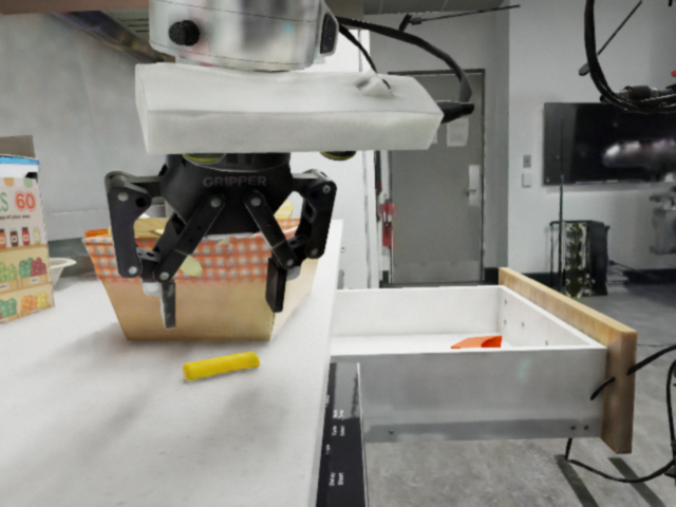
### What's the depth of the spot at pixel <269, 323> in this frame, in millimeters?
As far as I can tell, the spot at pixel <269, 323> is 437 mm from the camera.

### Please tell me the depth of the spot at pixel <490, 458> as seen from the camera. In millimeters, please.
Seen from the camera, the spot at pixel <490, 458> lies at a depth of 1824 mm.

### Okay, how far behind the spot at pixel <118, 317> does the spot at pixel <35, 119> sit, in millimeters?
Relative to the spot at pixel <118, 317>, the spot at pixel <35, 119> is further back by 593 mm.

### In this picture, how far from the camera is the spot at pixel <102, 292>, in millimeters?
From the lens, the spot at pixel <102, 292> is about 704 mm away.

